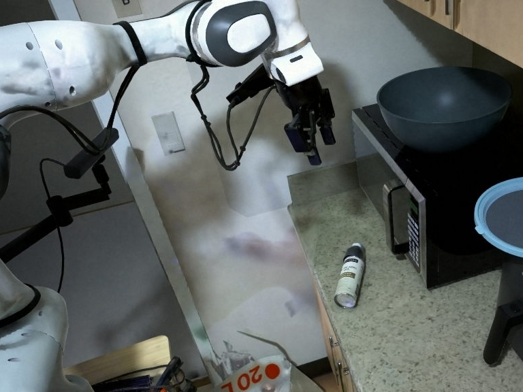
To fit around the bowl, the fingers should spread 0.9 feet.
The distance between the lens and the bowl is 3.9 feet.
